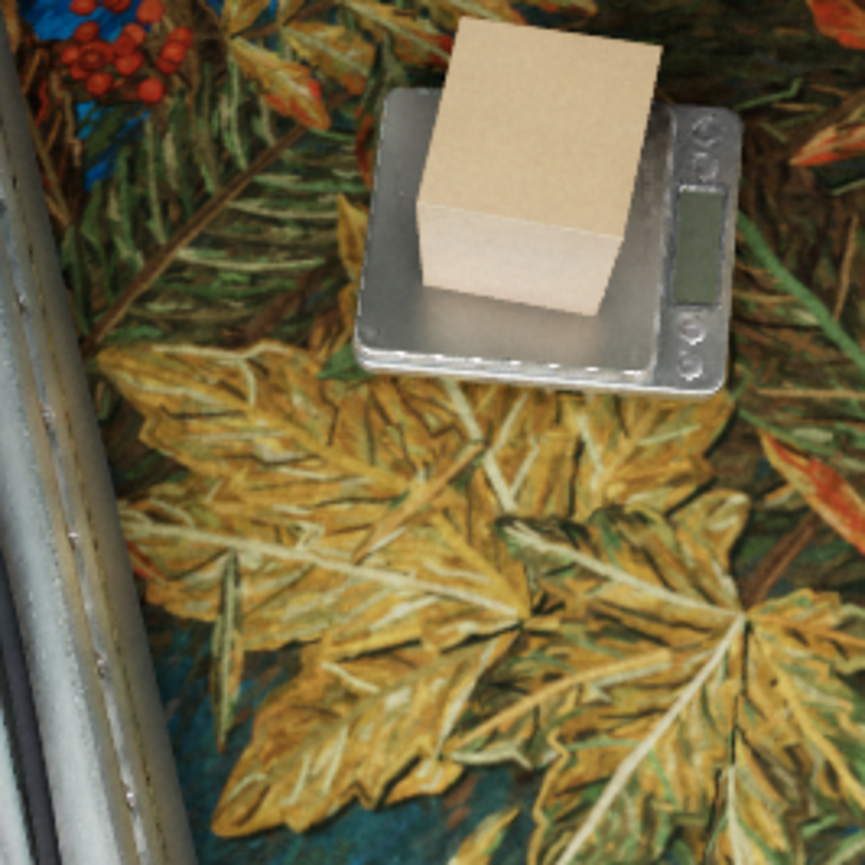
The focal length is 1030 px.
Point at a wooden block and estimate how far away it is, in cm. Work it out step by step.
Location: (521, 193)
Edge pixels: (504, 298), (558, 29)
Span in pixels = sqrt((558 - 504)**2 + (298 - 29)**2) = 274 px
Real span ~ 8.2 cm
Distance = focal length * real span / span in pixels = 1030 * 8.2 / 274 = 30.8 cm
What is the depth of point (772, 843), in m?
0.331
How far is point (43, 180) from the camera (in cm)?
39.3
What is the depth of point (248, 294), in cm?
37.8
